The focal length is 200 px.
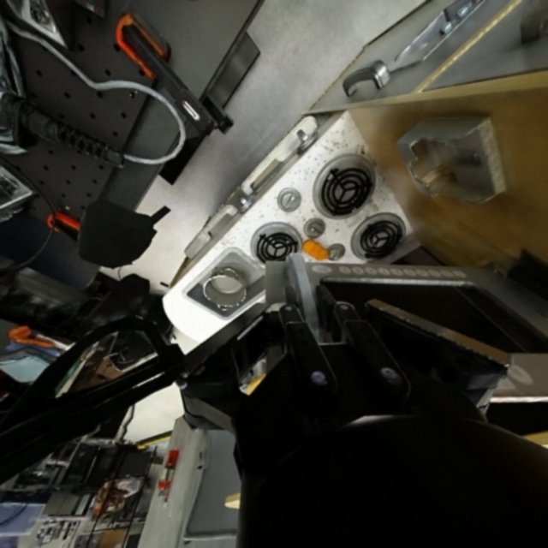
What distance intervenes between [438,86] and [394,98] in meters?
0.07

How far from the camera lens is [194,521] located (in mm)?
1126

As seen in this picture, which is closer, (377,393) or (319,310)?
(377,393)

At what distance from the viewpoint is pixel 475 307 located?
21.9 cm

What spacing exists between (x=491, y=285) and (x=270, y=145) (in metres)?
0.89

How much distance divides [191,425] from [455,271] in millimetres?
329

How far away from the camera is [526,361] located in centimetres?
16.0

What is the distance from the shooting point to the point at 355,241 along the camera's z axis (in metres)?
0.51

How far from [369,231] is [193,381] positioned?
518 mm

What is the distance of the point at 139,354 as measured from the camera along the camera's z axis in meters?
1.16

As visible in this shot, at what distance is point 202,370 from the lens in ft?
0.26

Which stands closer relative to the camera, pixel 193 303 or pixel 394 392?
pixel 394 392

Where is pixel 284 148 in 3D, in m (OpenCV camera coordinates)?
(0.027, -0.314, 0.503)

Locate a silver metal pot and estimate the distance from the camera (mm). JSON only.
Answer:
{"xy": [223, 281], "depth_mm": 671}

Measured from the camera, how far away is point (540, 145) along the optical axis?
0.414 ft

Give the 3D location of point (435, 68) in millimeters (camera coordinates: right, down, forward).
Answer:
(180, -229, 224)

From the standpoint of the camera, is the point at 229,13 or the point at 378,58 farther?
the point at 378,58

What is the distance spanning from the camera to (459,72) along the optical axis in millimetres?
174

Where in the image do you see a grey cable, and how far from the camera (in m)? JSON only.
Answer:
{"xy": [5, 85], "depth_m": 0.203}
